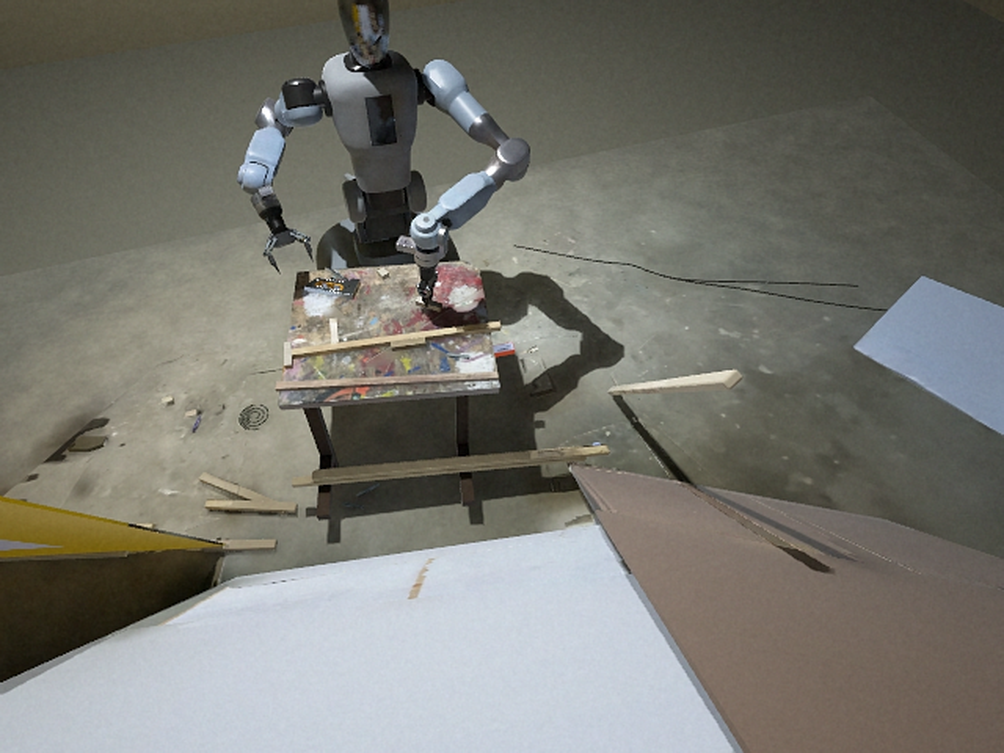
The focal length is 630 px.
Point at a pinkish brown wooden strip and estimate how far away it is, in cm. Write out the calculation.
Pixel: (298, 385)
Endpoints: (276, 386), (498, 375)
Size in pixels = sqrt((498 - 276)^2 + (386 - 375)^2) = 222 px
True size: about 64.7 cm
Distance = focal length * true size / size in pixels = 630 * 64.7 / 222 = 183.6 cm
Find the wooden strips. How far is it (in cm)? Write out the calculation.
Pixel: (441, 463)
Endpoints: (292, 479), (609, 451)
Size in pixels = sqrt((609 - 292)^2 + (479 - 451)^2) = 318 px
True size: about 104.3 cm
Distance = focal length * true size / size in pixels = 630 * 104.3 / 318 = 206.6 cm
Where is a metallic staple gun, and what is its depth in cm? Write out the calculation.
Pixel: (344, 287)
Endpoints: (315, 278), (359, 287)
Size in pixels = sqrt((359 - 315)^2 + (287 - 278)^2) = 45 px
True size: about 15.1 cm
Distance = focal length * true size / size in pixels = 630 * 15.1 / 45 = 211.4 cm
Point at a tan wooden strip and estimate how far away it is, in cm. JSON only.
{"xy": [402, 341], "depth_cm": 193.5}
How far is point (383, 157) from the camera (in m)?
1.95
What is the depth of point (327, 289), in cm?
205.4
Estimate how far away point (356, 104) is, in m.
1.81
